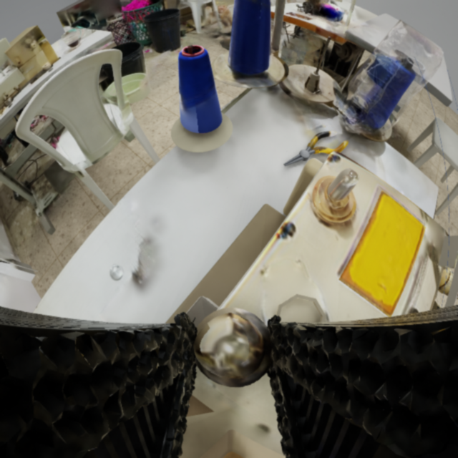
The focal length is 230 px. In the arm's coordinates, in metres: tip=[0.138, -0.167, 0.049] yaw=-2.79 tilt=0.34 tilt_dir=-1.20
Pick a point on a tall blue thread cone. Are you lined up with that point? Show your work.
Tall blue thread cone: pixel (247, 39)
Spot straight below the gripper: (231, 335)
Error right in the image: about 0.027 m
Error up in the image: about 0.377 m
Image right, in the arm's axes = (cos(yaw), sin(yaw)) = (cos(-2.79), sin(-2.79)) = (-0.939, -0.344)
Image up, in the arm's axes = (-sin(yaw), cos(yaw)) = (0.344, -0.939)
Move = error right * image right + error up * image up = 0.027 * (-0.939, -0.344) + 0.377 * (0.344, -0.939) = (0.104, -0.363) m
New position = tip + move = (0.138, -0.167) + (0.104, -0.363) = (0.242, -0.530) m
Length of the move = sqrt(0.104^2 + (-0.363)^2) = 0.378 m
Lined up (within 0.02 m)? 0.378 >= 0.02, so no
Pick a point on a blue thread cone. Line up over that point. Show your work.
Blue thread cone: pixel (401, 76)
Spot straight below the gripper: (231, 335)
Error right in the image: about 0.270 m
Error up in the image: about 0.315 m
Image right, in the arm's axes = (cos(yaw), sin(yaw)) = (cos(-2.79), sin(-2.79)) = (-0.939, -0.344)
Image up, in the arm's axes = (-sin(yaw), cos(yaw)) = (0.344, -0.939)
Move = error right * image right + error up * image up = 0.270 * (-0.939, -0.344) + 0.315 * (0.344, -0.939) = (-0.145, -0.389) m
New position = tip + move = (0.138, -0.167) + (-0.145, -0.389) = (-0.007, -0.556) m
Length of the move = sqrt((-0.145)^2 + (-0.389)^2) = 0.415 m
Lined up before the move (within 0.02 m)? 0.415 >= 0.02, so no
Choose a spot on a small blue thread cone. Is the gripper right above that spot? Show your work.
Small blue thread cone: pixel (203, 108)
Spot straight below the gripper: (231, 335)
Error right in the image: about -0.039 m
Error up in the image: about 0.275 m
Image right, in the arm's axes = (cos(yaw), sin(yaw)) = (cos(-2.79), sin(-2.79)) = (-0.939, -0.344)
Image up, in the arm's axes = (-sin(yaw), cos(yaw)) = (0.344, -0.939)
Move = error right * image right + error up * image up = -0.039 * (-0.939, -0.344) + 0.275 * (0.344, -0.939) = (0.131, -0.245) m
New position = tip + move = (0.138, -0.167) + (0.131, -0.245) = (0.269, -0.412) m
Length of the move = sqrt(0.131^2 + (-0.245)^2) = 0.278 m
Lined up (within 0.02 m)? 0.278 >= 0.02, so no
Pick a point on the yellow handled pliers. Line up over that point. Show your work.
Yellow handled pliers: pixel (305, 157)
Spot straight below the gripper: (231, 335)
Error right in the image: about 0.130 m
Error up in the image: about 0.255 m
Image right, in the arm's axes = (cos(yaw), sin(yaw)) = (cos(-2.79), sin(-2.79)) = (-0.939, -0.344)
Image up, in the arm's axes = (-sin(yaw), cos(yaw)) = (0.344, -0.939)
Move = error right * image right + error up * image up = 0.130 * (-0.939, -0.344) + 0.255 * (0.344, -0.939) = (-0.034, -0.284) m
New position = tip + move = (0.138, -0.167) + (-0.034, -0.284) = (0.104, -0.451) m
Length of the move = sqrt((-0.034)^2 + (-0.284)^2) = 0.286 m
Lined up before the move (within 0.02 m)? 0.286 >= 0.02, so no
